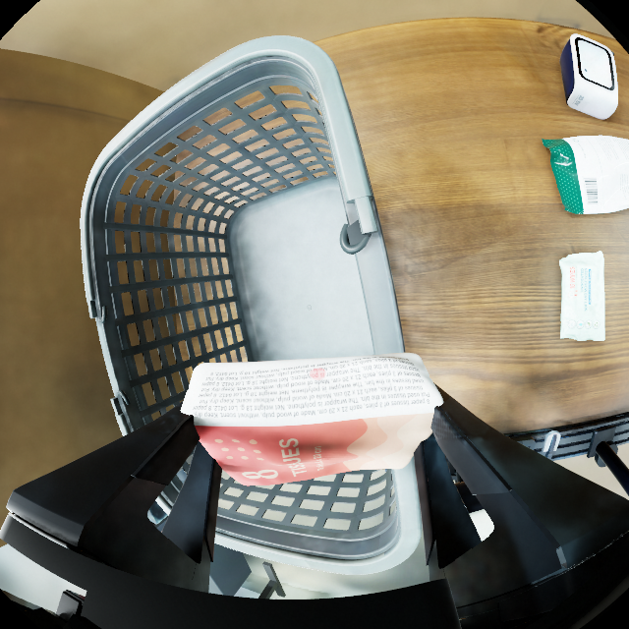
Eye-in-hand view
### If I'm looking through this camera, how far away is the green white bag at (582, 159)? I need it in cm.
24.2

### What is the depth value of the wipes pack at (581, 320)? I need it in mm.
284

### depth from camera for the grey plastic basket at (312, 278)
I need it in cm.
41.8

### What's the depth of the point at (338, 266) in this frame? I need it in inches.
15.8

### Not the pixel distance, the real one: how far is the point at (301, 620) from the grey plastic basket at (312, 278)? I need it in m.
0.408

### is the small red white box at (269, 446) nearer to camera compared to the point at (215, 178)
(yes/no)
Yes

